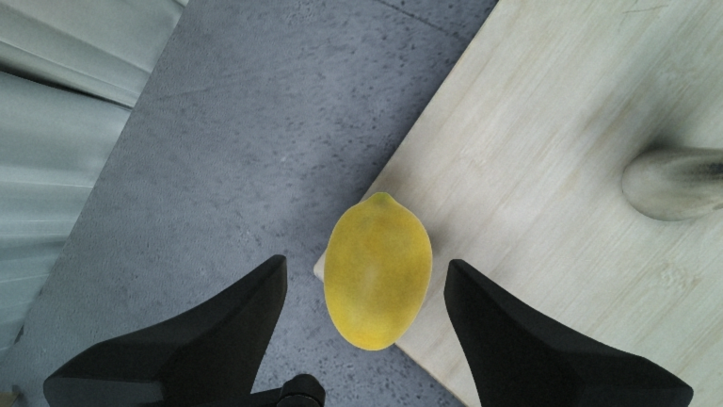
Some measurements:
### What's the grasp width for the yellow lemon? In cm, please.
5.5

### How far apart are the yellow lemon @ (x=370, y=252) and the silver metal jigger @ (x=691, y=194) in real space, point to point? In cm, please.
14.7

### Depth of the yellow lemon from the viewer? In cm, please.
12.2

### If I'm looking through this camera, how far away is the silver metal jigger? In cm, please.
11.8

